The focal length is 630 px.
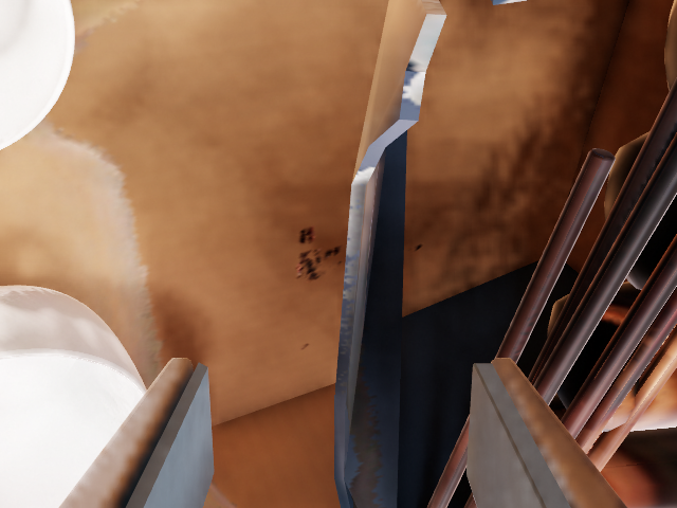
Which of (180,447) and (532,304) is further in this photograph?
(532,304)

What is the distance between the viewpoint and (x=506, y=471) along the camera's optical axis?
84 millimetres

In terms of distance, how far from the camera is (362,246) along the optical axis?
192 mm

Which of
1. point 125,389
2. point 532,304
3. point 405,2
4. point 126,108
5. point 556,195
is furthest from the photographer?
point 556,195

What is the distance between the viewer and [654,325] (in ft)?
0.595

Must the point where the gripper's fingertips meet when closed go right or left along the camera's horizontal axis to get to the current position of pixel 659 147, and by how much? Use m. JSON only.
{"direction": "right", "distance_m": 0.077}

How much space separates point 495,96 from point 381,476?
6.82 inches

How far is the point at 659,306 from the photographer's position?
0.564 feet

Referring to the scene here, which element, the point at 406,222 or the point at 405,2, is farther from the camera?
the point at 406,222

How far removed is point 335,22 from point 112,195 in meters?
0.104

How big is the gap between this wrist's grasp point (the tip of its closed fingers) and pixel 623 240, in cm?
9.6

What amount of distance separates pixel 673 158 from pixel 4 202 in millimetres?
206

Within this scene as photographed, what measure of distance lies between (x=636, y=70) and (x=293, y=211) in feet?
0.566

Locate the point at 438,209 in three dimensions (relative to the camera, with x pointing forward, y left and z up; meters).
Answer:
(0.313, -0.050, 0.022)

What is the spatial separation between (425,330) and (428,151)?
0.101 metres

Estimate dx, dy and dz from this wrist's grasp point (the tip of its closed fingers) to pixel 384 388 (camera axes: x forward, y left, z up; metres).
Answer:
(0.134, -0.017, -0.024)

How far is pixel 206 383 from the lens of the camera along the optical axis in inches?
4.10

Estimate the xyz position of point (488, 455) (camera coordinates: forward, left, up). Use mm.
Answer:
(94, -22, -30)

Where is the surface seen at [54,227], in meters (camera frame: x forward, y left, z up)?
(0.231, 0.104, 0.010)

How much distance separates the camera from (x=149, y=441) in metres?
0.082

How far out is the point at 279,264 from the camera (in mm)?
289

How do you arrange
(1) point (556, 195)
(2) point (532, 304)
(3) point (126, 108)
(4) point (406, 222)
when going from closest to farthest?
(2) point (532, 304) → (3) point (126, 108) → (4) point (406, 222) → (1) point (556, 195)

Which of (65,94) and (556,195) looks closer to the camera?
(65,94)

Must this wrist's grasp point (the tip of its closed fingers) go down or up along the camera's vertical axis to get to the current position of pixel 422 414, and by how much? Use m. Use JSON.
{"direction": "down", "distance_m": 0.048}

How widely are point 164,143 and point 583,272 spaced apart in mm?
150

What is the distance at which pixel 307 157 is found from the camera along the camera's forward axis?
0.261m

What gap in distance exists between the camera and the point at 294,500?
304 millimetres
